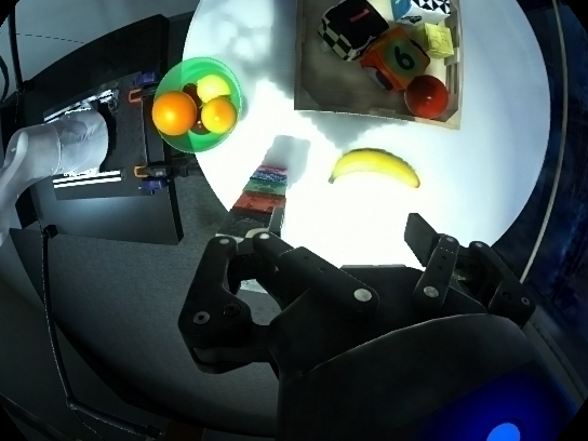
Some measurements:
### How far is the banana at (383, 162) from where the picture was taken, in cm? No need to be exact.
38cm

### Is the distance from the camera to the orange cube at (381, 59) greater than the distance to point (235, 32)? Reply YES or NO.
NO

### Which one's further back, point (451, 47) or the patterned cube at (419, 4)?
point (451, 47)

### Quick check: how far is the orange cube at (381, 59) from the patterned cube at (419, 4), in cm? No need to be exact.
13cm

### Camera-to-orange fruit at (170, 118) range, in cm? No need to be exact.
29cm

